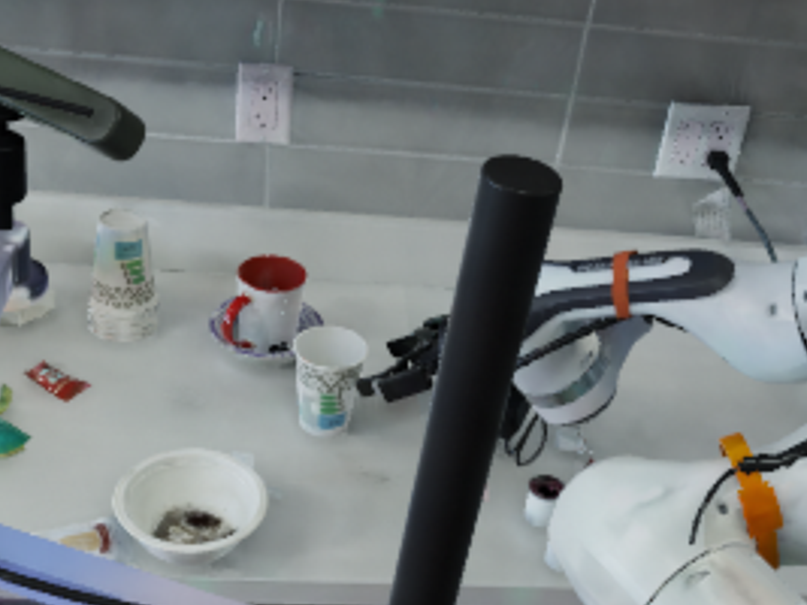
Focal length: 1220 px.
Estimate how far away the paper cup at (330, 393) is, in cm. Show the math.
Real size ≈ 13.1 cm
Edge pixels: (330, 326), (330, 434)
Size in pixels = 434 − 326 = 108 px
Depth = focal length × real size ÷ size in pixels = 1220 × 13.1 ÷ 108 = 148.0 cm
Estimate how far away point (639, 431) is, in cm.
157.4
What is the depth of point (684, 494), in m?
0.813
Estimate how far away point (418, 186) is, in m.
1.715
